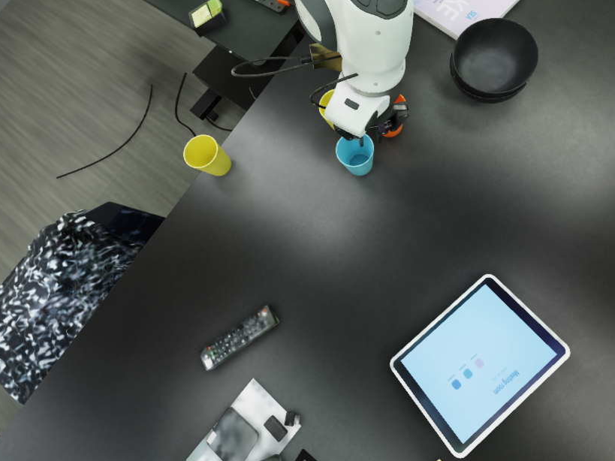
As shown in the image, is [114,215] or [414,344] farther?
[114,215]

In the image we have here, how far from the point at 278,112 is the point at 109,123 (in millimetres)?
1491

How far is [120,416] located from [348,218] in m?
0.62

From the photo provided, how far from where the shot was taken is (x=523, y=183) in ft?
2.17

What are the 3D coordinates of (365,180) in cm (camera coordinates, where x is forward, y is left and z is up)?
(76.2, -13.4, 11.3)

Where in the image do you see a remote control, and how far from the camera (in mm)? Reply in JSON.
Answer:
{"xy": [218, 356], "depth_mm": 752}

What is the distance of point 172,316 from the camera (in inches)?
32.52

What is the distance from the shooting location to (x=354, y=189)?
30.11 inches

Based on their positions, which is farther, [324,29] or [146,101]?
[146,101]

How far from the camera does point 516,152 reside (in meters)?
0.68

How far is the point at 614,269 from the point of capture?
583 millimetres

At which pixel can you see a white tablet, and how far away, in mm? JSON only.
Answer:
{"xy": [492, 329], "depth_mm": 586}

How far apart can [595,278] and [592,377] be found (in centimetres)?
17.7

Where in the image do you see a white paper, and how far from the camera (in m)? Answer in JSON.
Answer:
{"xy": [255, 405], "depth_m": 0.732}

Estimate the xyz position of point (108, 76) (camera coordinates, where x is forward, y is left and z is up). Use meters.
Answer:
(2.060, 1.046, 0.846)

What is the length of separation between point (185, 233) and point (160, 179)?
108.1cm

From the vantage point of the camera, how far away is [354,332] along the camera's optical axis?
2.313 ft

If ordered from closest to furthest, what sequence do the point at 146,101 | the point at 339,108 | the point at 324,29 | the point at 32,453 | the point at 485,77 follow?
the point at 324,29, the point at 339,108, the point at 485,77, the point at 32,453, the point at 146,101

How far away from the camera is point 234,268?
0.81 metres

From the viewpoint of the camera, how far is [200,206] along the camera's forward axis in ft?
2.84
